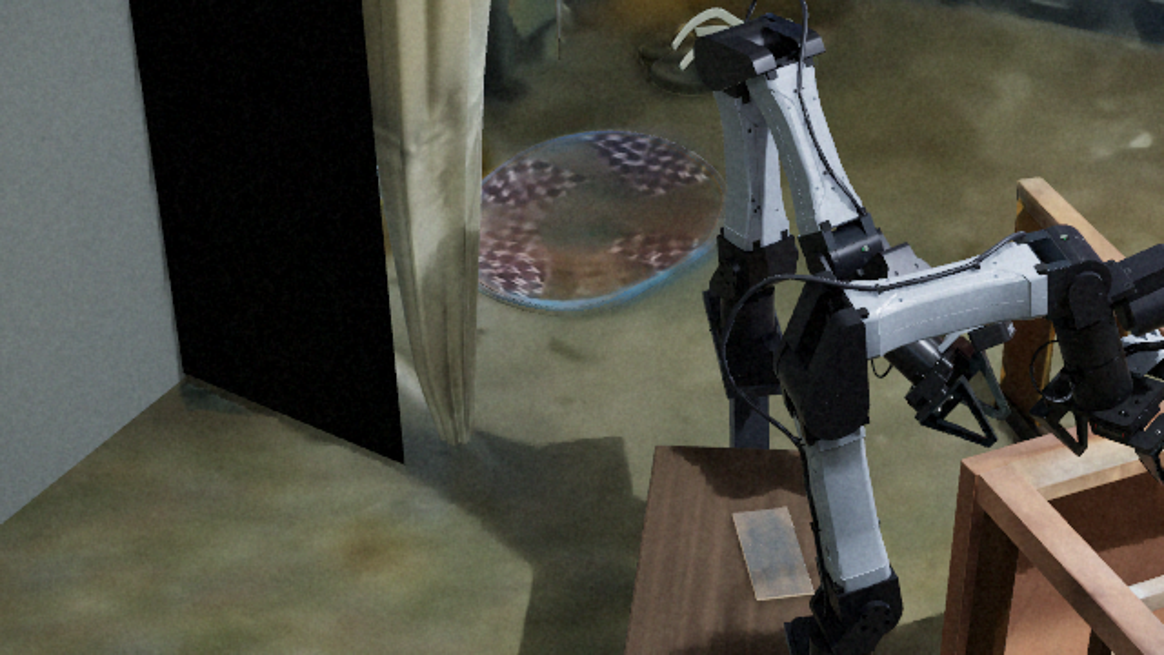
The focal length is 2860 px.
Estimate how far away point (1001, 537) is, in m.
3.109
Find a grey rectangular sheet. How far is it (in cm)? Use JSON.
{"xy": [759, 532], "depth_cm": 318.5}
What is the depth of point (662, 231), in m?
4.184
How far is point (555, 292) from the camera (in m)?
4.063
